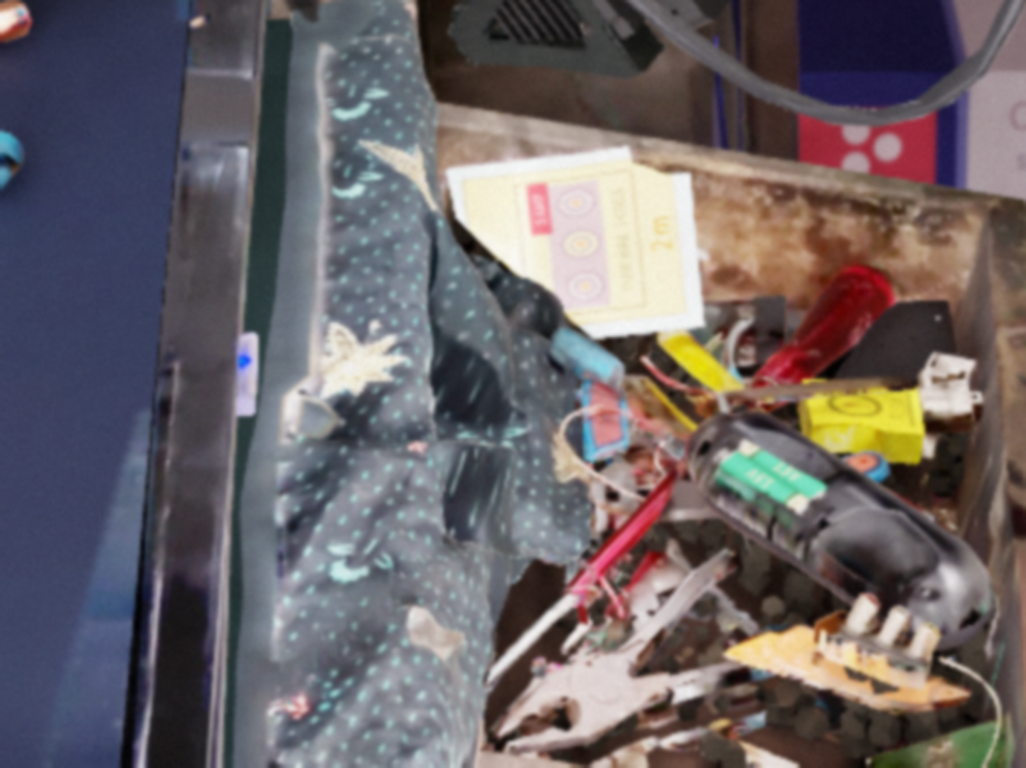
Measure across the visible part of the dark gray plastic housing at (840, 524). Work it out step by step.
Real size ≈ 4.7 cm
Edges: (808, 573), (870, 480)
Apparent size = sqrt((870 - 808)^2 + (573 - 480)^2) = 112 px
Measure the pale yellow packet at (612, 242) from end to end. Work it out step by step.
Real size ≈ 9.0 cm
Edges: (496, 255), (696, 233)
Apparent size = sqrt((696 - 496)^2 + (255 - 233)^2) = 201 px
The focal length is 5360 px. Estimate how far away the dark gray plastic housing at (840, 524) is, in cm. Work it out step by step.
Distance from the camera = focal length * real size / apparent size = 5360 * 4.7 / 112 = 224.9 cm
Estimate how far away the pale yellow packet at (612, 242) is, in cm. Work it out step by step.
Distance from the camera = focal length * real size / apparent size = 5360 * 9.0 / 201 = 240.0 cm
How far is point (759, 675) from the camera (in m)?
2.213
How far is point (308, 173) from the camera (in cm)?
223.4
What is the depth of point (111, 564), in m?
1.843
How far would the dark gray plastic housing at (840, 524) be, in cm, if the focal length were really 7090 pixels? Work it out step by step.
Distance from the camera = focal length * real size / apparent size = 7090 * 4.7 / 112 = 297.5 cm
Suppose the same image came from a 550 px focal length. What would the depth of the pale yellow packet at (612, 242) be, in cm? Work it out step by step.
Distance from the camera = focal length * real size / apparent size = 550 * 9.0 / 201 = 24.6 cm
